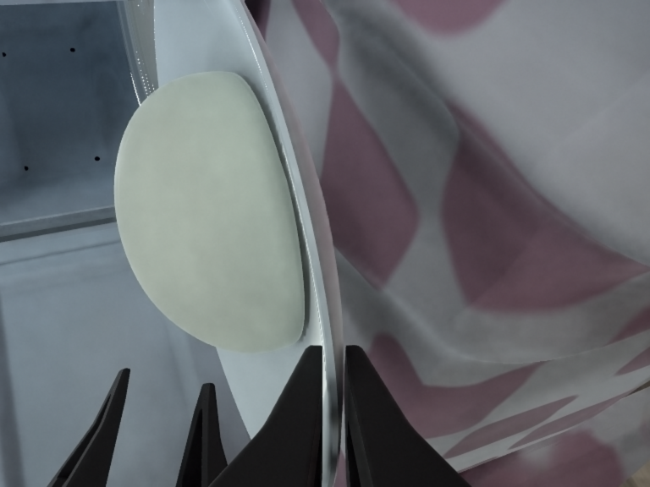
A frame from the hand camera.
Of the spot at 587,51 and the spot at 608,429, the camera is farther from the spot at 608,429.
Of the spot at 322,162 and the steamed bun @ 198,221, the camera is farther from the spot at 322,162.
Of the spot at 221,126 and the spot at 533,221, the camera is farther from the spot at 533,221.
The distance from the camera to the spot at 498,72 is 13.9 cm.
